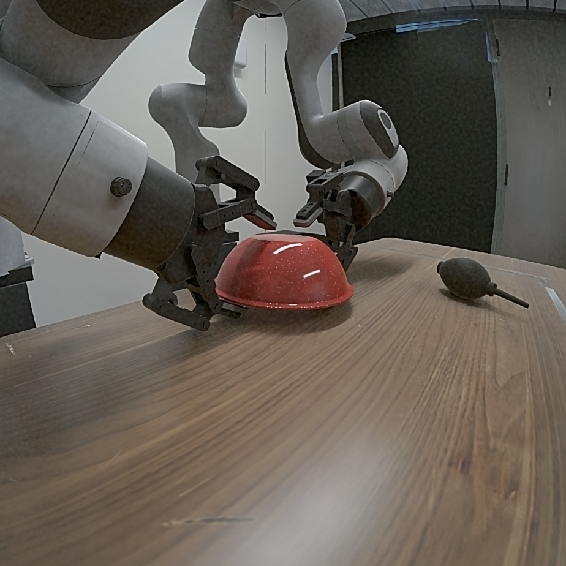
- range to the red bowl located at <282, 282>: 27 cm
- closer to camera (pixel <235, 22> vs the black air blower located at <467, 283>): The black air blower located at <467, 283>
- closer one (pixel <313, 486>, pixel <470, 242>): Pixel <313, 486>
